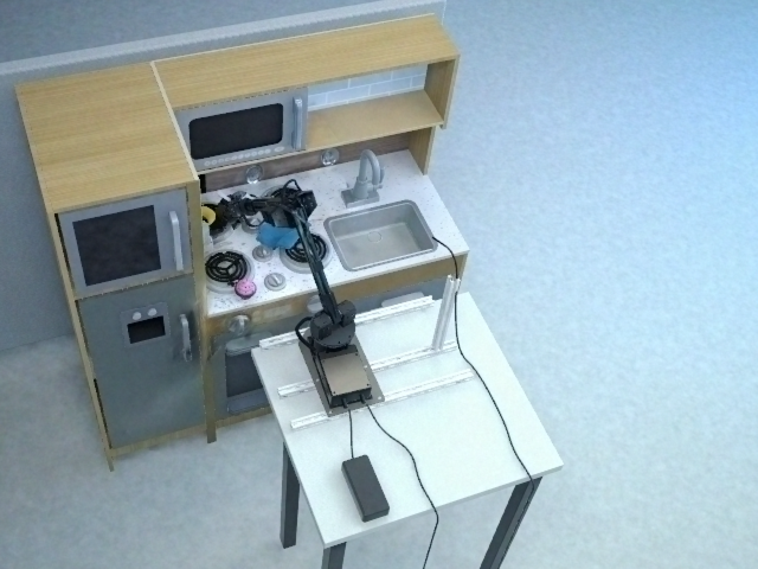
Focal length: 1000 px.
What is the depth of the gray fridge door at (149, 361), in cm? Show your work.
Physical size ≈ 25.5 cm
Endpoints: (94, 374), (200, 350)
Apparent size = sqrt((200 - 94)^2 + (374 - 350)^2) = 109 px
Depth = focal length * physical size / apparent size = 1000 * 25.5 / 109 = 233.9 cm
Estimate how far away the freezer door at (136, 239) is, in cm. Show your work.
Physical size ≈ 24.8 cm
Endpoints: (67, 254), (188, 229)
Apparent size = sqrt((188 - 67)^2 + (254 - 229)^2) = 124 px
Depth = focal length * physical size / apparent size = 1000 * 24.8 / 124 = 200.0 cm
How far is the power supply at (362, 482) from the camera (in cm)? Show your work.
Physical size ≈ 13.0 cm
Endpoints: (353, 458), (377, 517)
Apparent size = sqrt((377 - 353)^2 + (517 - 458)^2) = 64 px
Depth = focal length * physical size / apparent size = 1000 * 13.0 / 64 = 203.1 cm
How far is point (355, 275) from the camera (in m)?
2.482
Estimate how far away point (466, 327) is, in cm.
232.6
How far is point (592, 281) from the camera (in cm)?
334.0
